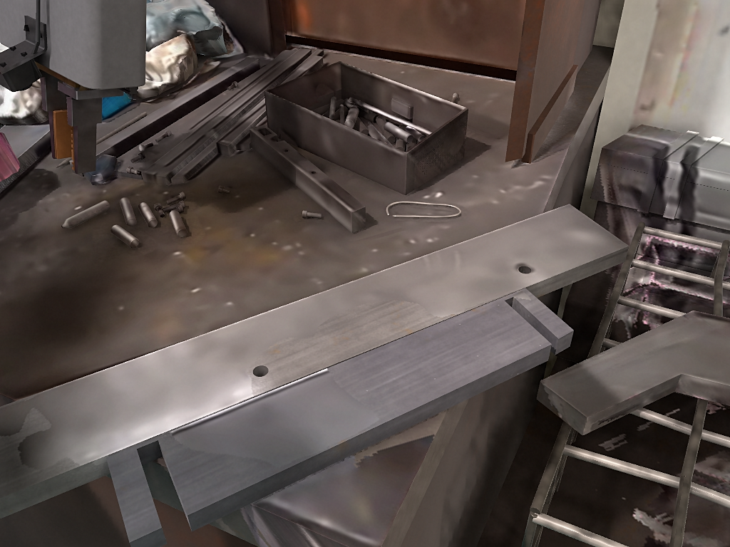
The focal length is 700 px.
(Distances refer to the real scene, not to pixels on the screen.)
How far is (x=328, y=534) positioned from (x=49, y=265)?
1.052 ft

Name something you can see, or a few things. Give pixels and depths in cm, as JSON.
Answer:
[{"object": "pointed pin", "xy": [76, 217], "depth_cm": 57.8}, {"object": "grey steel mesh cages", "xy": [552, 486], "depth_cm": 58.8}, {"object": "grey steel flat bar", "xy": [352, 207], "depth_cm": 56.3}, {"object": "long grey steel plate", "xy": [569, 246], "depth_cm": 52.8}]

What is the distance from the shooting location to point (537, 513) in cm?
51.0

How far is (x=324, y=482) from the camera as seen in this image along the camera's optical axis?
0.383 meters

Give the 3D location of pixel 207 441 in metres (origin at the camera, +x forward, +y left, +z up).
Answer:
(0.387, 0.087, -0.093)

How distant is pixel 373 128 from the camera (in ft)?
2.283

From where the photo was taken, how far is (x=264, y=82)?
0.790 metres

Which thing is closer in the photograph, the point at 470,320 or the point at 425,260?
the point at 470,320

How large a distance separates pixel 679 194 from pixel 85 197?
0.618 meters

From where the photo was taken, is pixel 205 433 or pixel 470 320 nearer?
pixel 205 433

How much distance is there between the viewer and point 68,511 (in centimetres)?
73.2

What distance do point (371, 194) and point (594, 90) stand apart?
336 millimetres

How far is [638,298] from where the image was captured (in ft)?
2.592

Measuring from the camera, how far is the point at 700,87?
82.1cm

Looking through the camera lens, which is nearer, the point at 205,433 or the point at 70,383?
the point at 205,433

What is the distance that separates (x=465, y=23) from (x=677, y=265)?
14.90 inches

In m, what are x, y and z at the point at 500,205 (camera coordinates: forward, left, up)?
(0.603, -0.117, 0.058)

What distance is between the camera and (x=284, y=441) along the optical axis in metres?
0.386
